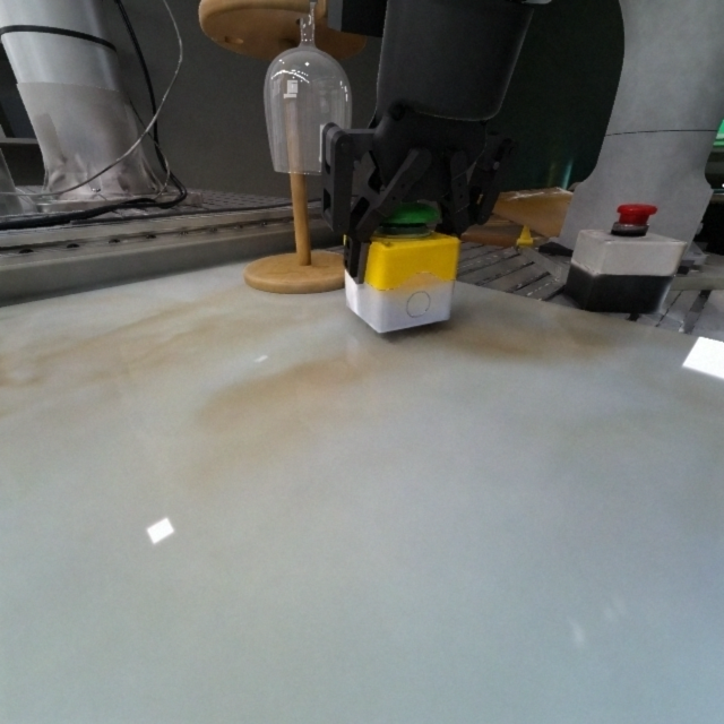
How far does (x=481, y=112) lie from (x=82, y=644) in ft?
0.920

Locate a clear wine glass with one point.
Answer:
(293, 103)

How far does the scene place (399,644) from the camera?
4.18 inches

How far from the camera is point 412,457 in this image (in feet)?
0.571

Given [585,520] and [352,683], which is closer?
[352,683]

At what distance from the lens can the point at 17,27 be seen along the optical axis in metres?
0.441

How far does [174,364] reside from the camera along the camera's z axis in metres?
0.255

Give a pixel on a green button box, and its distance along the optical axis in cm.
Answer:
(412, 294), 26.6 cm

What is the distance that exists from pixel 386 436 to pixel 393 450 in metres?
0.011

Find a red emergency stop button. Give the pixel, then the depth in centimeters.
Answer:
(613, 273), 32.7 centimeters

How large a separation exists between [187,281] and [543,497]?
0.447 meters

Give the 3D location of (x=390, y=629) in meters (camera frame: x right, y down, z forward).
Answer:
(0.009, 0.085, 0.109)

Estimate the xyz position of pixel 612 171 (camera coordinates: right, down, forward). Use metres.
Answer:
(0.308, -0.234, 0.426)

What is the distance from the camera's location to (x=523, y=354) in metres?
0.269

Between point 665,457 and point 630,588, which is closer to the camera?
point 630,588

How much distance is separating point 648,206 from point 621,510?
31.0 centimetres

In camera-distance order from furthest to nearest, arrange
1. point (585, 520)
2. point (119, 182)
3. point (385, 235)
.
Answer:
point (119, 182) > point (385, 235) > point (585, 520)

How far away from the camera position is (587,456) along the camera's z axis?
0.573 feet

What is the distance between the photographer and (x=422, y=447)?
0.591ft

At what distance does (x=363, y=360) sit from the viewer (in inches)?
10.27
